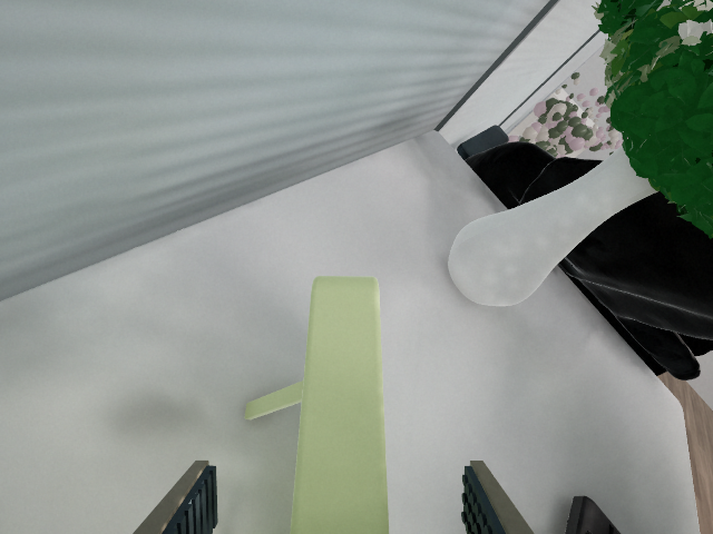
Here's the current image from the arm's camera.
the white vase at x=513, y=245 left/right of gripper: right
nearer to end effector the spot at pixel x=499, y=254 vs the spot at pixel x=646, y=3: the spot at pixel x=499, y=254
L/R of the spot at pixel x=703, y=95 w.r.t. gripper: right
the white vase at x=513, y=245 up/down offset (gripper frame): 7.4 cm up
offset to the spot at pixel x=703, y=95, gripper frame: 23.1 cm right, then 17.4 cm up, then 12.4 cm forward
